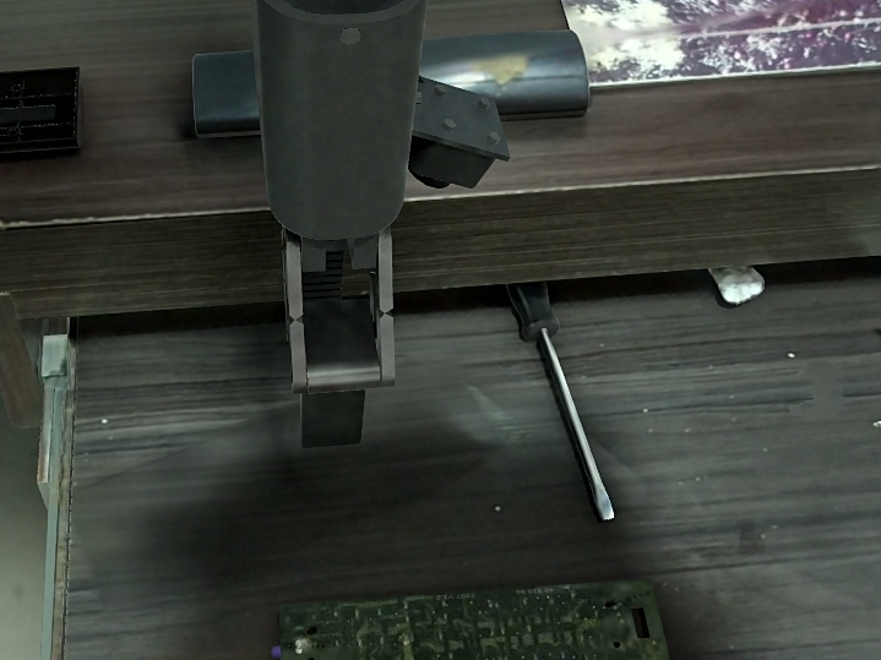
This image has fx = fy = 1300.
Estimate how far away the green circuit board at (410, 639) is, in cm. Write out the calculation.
Actual size ≈ 15.8 cm
Opposite edges: (272, 650), (661, 621)
Apparent size = √((661 - 272)² + (650 - 621)²) = 390 px
Depth = focal length × actual size / apparent size = 1300 × 15.8 / 390 = 52.7 cm
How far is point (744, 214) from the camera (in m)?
0.565
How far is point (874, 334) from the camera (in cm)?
62.9
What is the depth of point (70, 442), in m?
0.595
